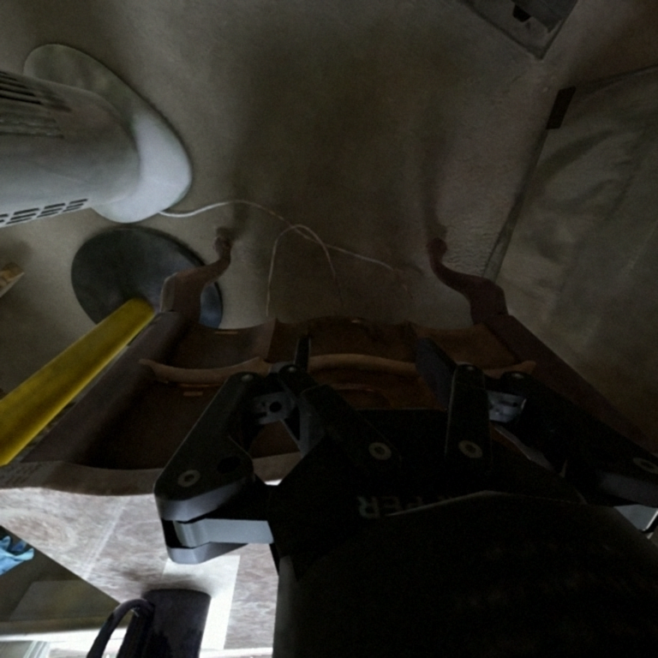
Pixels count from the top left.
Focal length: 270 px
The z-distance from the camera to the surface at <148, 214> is 57.8cm.
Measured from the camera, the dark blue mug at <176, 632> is 27.7cm away.
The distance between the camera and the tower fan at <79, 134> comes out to 35.9cm.
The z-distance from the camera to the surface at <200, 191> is 57.4cm.
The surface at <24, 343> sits 77.3cm from the camera.
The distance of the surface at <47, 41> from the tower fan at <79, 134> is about 26.4cm.
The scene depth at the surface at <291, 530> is 6.0cm.
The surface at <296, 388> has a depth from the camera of 10.7cm.
